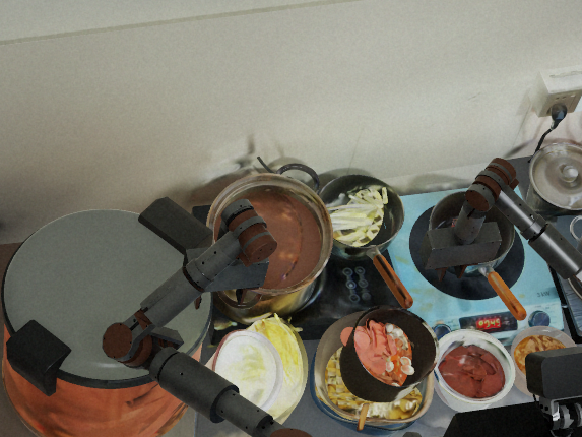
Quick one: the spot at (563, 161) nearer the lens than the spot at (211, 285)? No
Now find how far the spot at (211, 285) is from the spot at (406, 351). The real-world distance between the spot at (406, 351) and the spot at (211, 285) is approximately 0.62m.
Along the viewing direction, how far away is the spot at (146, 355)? The spot at (146, 355) is at a depth of 3.27m.
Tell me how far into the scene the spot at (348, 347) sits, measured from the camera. From the viewpoint of this photo, the spot at (348, 347) is 3.73m away.
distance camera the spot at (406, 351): Looking through the camera, the spot at (406, 351) is about 3.81m away.
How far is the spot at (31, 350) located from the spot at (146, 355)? Measured in 3D, the distance from the spot at (31, 350) to the spot at (146, 355) is 0.22m.
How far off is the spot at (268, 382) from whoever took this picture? The distance from the camera to the spot at (268, 382) comes out to 3.64m.
